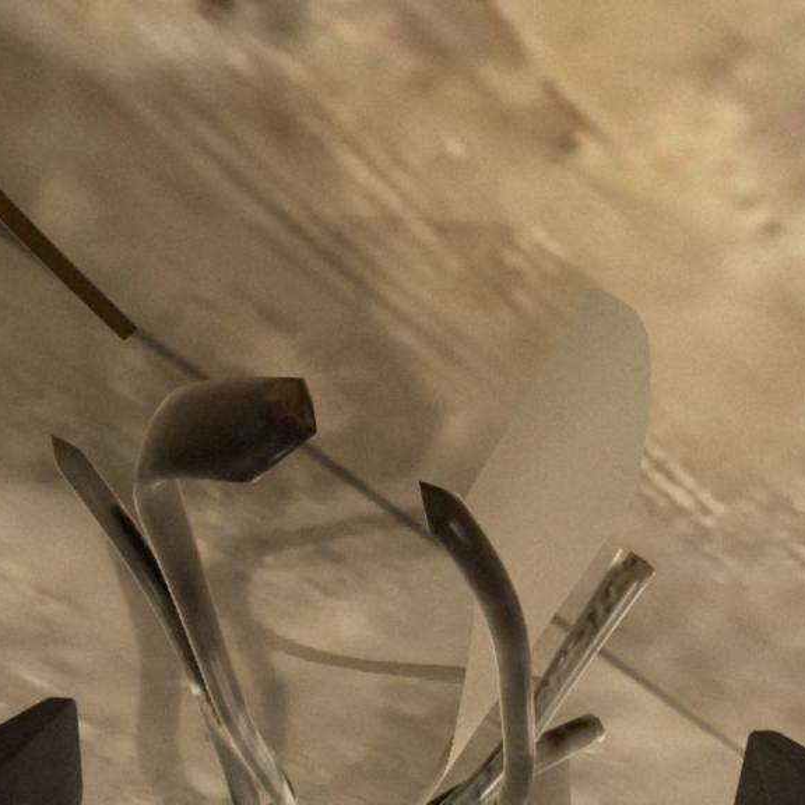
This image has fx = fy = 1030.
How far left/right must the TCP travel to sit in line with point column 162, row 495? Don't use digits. left twenty-seven millimetres
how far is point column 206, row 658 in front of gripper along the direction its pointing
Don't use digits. twenty-eight millimetres
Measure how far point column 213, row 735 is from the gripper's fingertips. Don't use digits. sixty-one millimetres
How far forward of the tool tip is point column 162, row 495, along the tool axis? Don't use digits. nine millimetres
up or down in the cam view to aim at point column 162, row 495 up
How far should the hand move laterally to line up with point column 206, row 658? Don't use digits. left twenty-eight millimetres
